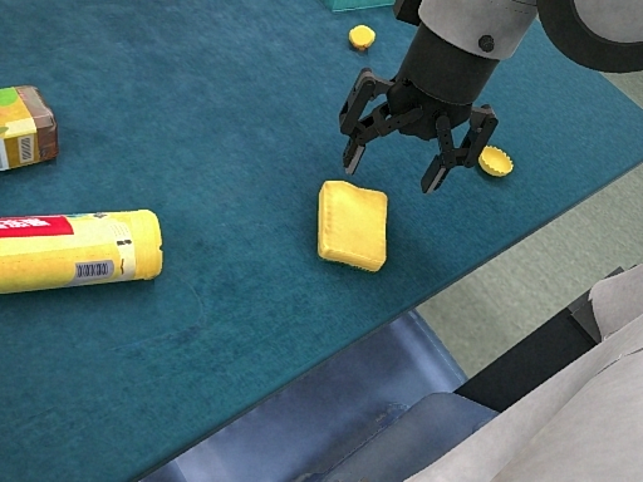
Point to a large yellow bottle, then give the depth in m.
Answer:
(65, 252), 0.417 m

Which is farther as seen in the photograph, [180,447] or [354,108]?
[354,108]

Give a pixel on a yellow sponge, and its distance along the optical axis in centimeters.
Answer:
(347, 208), 58.2 centimeters

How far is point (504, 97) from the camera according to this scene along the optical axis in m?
0.885

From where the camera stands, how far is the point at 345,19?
870mm

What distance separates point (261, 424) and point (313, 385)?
0.349 ft

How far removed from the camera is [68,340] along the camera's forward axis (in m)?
0.432

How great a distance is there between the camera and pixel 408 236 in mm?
625

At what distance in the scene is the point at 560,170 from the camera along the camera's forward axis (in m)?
0.811

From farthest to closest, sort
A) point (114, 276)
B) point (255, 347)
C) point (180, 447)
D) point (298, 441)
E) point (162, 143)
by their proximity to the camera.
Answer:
point (298, 441) → point (162, 143) → point (255, 347) → point (114, 276) → point (180, 447)

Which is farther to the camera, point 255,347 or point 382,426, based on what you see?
point 382,426

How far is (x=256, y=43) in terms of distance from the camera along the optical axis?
75.3 cm

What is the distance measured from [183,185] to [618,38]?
407mm

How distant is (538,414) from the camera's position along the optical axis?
19.6cm

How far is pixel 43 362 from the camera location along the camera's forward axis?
417 mm

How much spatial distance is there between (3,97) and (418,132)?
37.7cm

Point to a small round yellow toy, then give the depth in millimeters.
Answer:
(359, 39), 810 millimeters

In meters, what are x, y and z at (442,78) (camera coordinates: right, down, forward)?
(0.100, -0.135, 0.451)

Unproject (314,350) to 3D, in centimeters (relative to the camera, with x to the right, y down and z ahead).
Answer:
(-0.6, 10.1, 49.8)

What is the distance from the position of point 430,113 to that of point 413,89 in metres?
0.031
